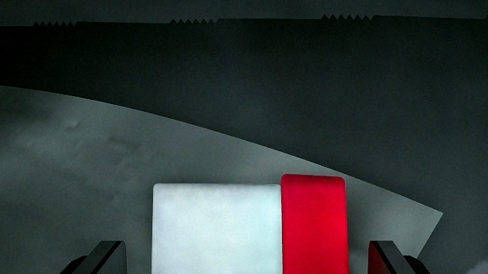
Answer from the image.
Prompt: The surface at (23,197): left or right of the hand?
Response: Left.

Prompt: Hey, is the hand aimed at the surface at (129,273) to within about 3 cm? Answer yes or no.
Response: No.

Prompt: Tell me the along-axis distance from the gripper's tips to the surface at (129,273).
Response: 0.010 m.

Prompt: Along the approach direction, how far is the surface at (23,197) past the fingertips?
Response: 0.019 m.

